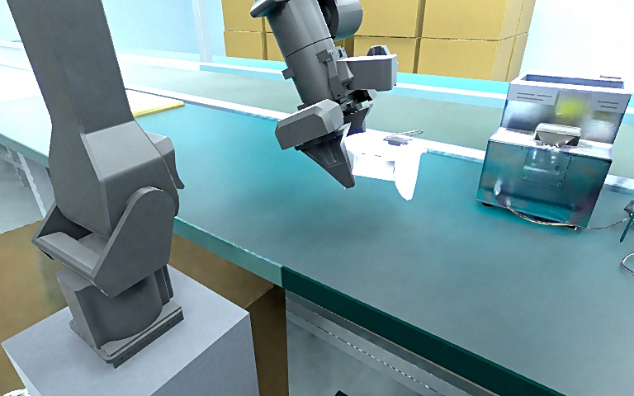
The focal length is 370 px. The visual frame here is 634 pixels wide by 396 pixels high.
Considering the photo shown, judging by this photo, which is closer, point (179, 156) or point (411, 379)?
point (179, 156)

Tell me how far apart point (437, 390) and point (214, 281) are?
22.69 inches

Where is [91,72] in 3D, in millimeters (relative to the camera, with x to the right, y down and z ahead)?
(-134, -75, 219)

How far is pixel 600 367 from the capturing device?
271mm

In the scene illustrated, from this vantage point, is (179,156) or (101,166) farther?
(179,156)

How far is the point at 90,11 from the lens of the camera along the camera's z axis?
0.692 feet

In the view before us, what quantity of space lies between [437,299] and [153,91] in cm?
109.9

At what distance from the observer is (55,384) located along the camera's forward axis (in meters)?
0.264

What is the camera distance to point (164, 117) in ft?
2.976

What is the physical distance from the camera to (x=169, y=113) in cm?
94.3

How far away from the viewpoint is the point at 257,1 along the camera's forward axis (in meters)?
0.369

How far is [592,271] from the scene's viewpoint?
369mm

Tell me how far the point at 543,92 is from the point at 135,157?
0.460 meters

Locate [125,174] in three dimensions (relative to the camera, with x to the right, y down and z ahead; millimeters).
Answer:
(-123, -15, 238)

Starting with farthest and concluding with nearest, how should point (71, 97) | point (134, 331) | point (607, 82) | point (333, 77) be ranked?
1. point (607, 82)
2. point (333, 77)
3. point (134, 331)
4. point (71, 97)

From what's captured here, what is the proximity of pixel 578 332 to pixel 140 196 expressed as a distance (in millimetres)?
352

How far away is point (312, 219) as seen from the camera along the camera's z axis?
0.464m

